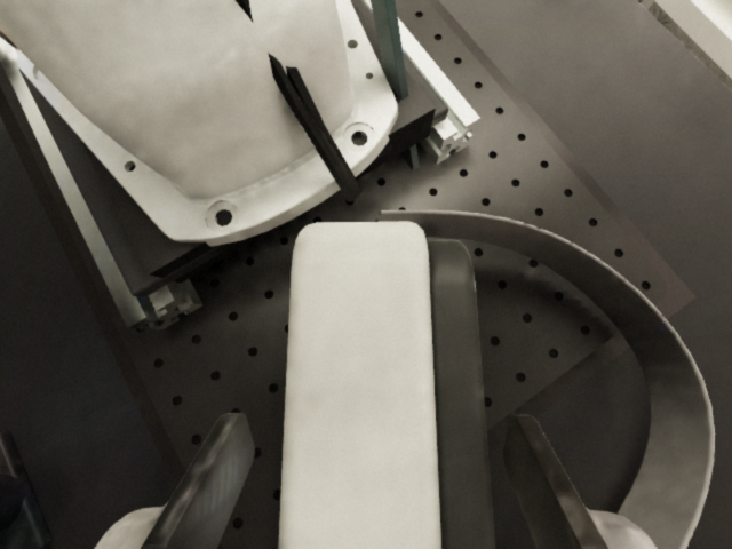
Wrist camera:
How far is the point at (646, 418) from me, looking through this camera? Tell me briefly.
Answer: 17.9 centimetres from the camera.
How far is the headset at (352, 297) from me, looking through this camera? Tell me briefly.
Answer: 11.4 centimetres from the camera.
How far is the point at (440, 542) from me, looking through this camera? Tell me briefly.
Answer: 10.0 centimetres from the camera.
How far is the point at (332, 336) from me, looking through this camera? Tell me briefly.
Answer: 11.2 centimetres from the camera.
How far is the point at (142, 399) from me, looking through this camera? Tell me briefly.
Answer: 19.9 centimetres from the camera.
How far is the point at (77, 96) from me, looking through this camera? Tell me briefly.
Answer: 10.8 centimetres from the camera.
